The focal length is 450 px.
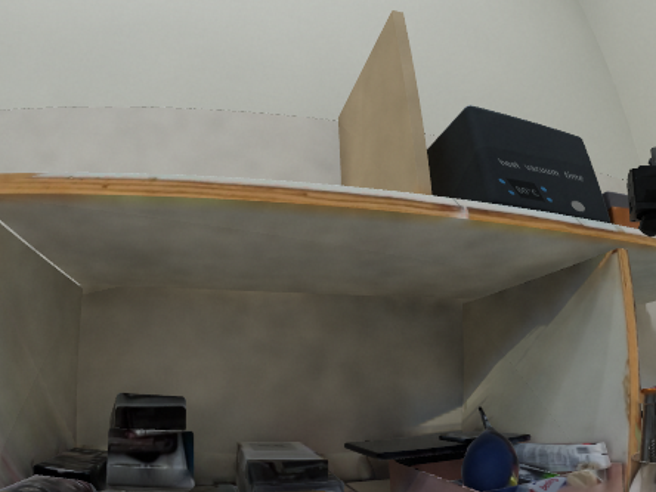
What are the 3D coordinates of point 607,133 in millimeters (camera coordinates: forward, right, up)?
(1005, 728, 299)

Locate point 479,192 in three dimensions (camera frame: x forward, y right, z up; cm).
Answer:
(43.1, 15.0, 5.3)

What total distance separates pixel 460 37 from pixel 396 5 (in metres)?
0.16

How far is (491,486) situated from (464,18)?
100.7cm

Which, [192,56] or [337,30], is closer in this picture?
[192,56]

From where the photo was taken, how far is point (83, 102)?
682mm

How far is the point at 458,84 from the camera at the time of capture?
896 millimetres

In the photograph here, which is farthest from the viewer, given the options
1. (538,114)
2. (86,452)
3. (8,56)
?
(538,114)

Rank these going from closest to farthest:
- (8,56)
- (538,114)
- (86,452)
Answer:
(86,452) < (8,56) < (538,114)

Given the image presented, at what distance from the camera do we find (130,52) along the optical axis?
73.2 centimetres

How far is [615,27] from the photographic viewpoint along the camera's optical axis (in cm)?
105.7

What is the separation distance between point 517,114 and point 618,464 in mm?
764

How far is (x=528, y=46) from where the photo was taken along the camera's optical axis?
1014 mm

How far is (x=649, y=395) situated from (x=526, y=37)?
39.11 inches

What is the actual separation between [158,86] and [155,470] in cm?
62.1

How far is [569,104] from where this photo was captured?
3.245ft

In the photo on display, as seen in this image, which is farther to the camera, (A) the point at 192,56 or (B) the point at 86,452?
(A) the point at 192,56

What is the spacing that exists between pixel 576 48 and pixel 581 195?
36.20 inches

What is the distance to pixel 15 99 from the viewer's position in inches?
25.65

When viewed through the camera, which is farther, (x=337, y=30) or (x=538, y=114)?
(x=538, y=114)

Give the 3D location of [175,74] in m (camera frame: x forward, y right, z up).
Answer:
(0.739, -0.265, 0.311)

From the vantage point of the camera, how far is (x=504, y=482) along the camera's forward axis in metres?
0.34

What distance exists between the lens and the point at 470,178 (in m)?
0.45
